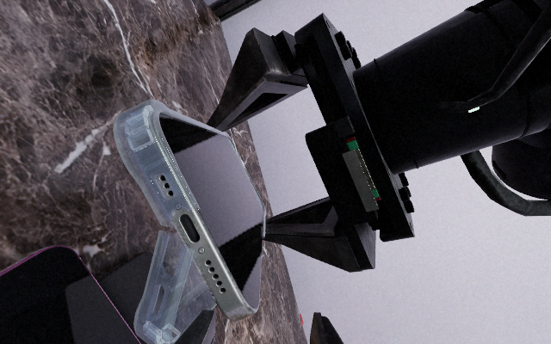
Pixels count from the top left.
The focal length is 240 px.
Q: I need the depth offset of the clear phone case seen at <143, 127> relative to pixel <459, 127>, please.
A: -1.1 in.
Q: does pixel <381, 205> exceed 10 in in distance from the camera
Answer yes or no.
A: No.
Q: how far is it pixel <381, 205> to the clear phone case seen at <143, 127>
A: 3.8 in.
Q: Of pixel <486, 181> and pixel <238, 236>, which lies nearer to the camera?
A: Pixel <238, 236>.
